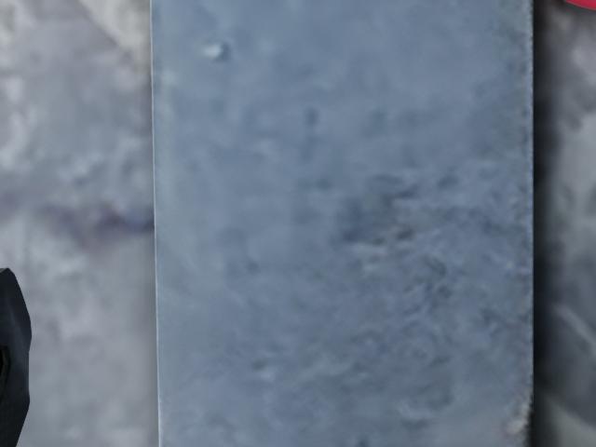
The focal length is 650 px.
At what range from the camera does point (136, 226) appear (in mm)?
166

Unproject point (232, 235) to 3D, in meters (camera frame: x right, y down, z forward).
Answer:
(-0.016, 0.003, 0.156)

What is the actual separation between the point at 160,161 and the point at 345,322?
0.191 ft

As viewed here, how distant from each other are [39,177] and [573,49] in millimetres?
138

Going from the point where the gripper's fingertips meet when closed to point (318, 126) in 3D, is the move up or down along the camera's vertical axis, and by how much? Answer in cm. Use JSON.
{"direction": "up", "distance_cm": 3.7}

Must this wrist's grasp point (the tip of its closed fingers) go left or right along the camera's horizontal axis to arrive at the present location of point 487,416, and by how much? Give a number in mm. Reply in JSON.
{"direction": "right", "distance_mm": 41}

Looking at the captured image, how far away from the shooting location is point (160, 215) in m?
0.156

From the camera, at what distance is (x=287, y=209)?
6.11 inches

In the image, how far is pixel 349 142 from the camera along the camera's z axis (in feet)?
0.507

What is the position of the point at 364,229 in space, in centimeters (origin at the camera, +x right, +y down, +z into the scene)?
(1.6, 0.1, 15.5)

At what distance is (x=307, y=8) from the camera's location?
0.508 feet

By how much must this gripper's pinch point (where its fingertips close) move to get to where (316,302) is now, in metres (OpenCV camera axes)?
(0.000, 0.005, 0.054)

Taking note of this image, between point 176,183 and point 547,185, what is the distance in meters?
0.091

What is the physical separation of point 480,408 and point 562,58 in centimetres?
8.8

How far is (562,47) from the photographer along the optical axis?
163 millimetres

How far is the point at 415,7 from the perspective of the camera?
0.154 m

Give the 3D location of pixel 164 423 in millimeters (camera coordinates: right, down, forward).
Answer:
(-32, 48, 156)

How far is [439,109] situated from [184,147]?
61mm

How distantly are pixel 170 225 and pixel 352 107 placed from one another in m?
0.051

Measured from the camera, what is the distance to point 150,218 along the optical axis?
0.166m

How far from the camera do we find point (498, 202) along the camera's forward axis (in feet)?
0.504

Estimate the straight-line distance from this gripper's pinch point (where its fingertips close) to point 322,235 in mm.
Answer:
55
